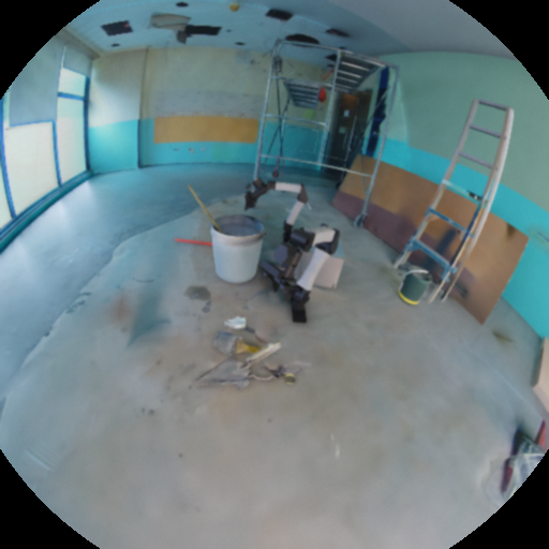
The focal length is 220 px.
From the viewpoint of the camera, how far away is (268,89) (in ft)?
5.251

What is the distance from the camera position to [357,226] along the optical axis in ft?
7.264

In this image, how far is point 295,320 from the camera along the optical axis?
106.1 cm

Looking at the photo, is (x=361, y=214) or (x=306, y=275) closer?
(x=306, y=275)

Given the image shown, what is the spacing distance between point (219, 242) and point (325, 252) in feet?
1.717

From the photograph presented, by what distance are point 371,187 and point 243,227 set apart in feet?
4.953

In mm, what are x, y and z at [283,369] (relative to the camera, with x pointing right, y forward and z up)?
(36, 842, -380)

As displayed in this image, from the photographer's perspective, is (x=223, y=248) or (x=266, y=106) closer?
(x=223, y=248)

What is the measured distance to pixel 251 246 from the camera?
1118 millimetres

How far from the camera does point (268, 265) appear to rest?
0.783 meters

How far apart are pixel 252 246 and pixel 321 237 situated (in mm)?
384

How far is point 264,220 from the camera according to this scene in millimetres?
2032

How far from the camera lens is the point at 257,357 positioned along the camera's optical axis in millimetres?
806

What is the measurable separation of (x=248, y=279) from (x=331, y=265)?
0.481 metres

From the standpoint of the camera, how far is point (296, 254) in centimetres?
80.4

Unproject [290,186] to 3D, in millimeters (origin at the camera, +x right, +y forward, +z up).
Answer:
(109, 1489, 622)

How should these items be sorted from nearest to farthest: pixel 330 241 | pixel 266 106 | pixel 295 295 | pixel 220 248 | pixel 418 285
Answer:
pixel 330 241 < pixel 295 295 < pixel 220 248 < pixel 418 285 < pixel 266 106
